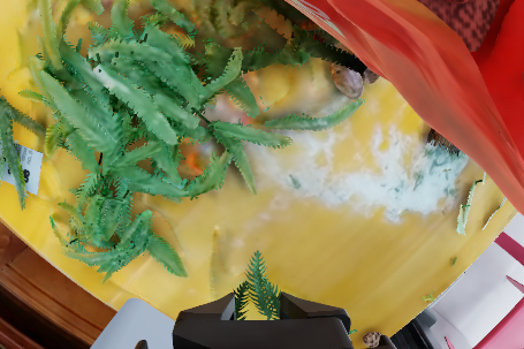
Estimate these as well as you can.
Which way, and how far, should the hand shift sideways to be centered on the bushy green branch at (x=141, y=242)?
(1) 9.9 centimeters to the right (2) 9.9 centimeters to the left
2

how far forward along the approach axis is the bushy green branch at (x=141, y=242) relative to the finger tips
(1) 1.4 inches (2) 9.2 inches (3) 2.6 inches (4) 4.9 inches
3

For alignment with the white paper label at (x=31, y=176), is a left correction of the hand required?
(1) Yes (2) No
1

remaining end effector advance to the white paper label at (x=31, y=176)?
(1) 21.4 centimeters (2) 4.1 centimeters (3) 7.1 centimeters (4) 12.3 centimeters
3

